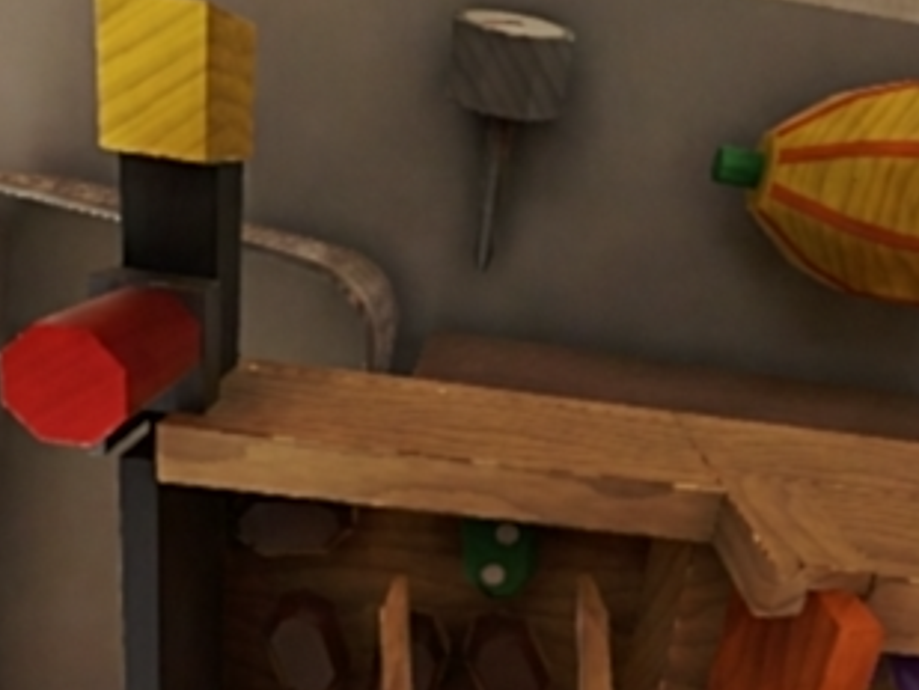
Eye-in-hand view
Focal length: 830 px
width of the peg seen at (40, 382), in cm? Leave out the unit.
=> 1.4
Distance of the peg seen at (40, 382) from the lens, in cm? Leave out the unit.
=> 9.5
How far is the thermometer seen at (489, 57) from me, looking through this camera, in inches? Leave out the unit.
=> 6.9
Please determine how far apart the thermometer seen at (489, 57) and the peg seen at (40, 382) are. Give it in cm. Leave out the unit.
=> 11.9
